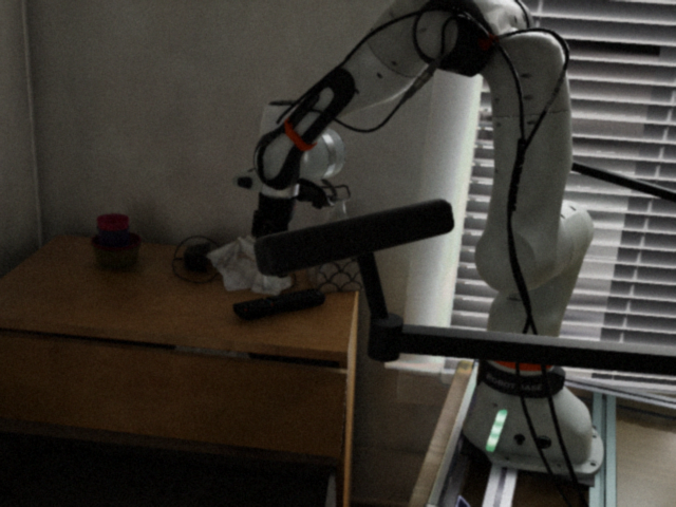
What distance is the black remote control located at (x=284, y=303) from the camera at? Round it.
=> 1.6 m
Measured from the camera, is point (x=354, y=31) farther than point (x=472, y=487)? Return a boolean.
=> true
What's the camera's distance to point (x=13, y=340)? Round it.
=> 1.5 m
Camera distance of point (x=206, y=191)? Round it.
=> 1.9 m
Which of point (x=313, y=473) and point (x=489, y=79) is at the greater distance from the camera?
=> point (x=313, y=473)
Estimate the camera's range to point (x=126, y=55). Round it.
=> 1.8 m
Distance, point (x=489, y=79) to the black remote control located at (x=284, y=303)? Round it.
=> 0.7 m
